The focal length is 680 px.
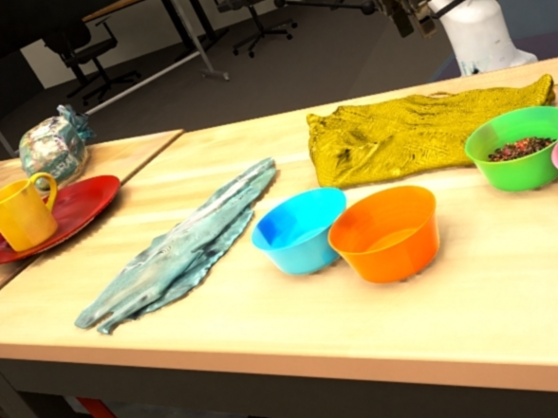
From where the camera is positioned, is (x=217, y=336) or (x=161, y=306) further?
(x=161, y=306)

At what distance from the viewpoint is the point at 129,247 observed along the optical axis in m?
1.067

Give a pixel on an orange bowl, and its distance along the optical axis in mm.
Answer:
(388,247), 643 mm

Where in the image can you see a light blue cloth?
(210, 242)

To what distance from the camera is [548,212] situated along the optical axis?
2.172ft

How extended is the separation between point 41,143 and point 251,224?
727mm

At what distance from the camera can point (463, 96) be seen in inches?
37.56

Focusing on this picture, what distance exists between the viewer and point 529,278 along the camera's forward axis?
1.951 ft

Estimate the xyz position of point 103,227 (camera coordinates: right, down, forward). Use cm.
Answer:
(-29.1, 2.9, 119.5)

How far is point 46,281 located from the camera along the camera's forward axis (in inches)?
43.21

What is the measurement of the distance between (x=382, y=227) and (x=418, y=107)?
0.305 m

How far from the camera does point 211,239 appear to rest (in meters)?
0.937

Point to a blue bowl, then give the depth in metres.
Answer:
[300,236], 0.840 metres

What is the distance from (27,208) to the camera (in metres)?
1.210

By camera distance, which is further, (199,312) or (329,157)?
(329,157)

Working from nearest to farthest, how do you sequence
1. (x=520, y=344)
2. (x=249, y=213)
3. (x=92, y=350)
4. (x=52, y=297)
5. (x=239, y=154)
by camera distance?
1. (x=520, y=344)
2. (x=92, y=350)
3. (x=249, y=213)
4. (x=52, y=297)
5. (x=239, y=154)

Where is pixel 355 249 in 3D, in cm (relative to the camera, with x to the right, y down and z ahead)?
(8.3, 4.4, 73.7)

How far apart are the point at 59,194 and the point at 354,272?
2.705 feet

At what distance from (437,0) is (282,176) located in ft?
1.580

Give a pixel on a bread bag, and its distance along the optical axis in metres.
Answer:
(66, 143), 1.523 metres

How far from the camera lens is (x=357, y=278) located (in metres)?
0.720
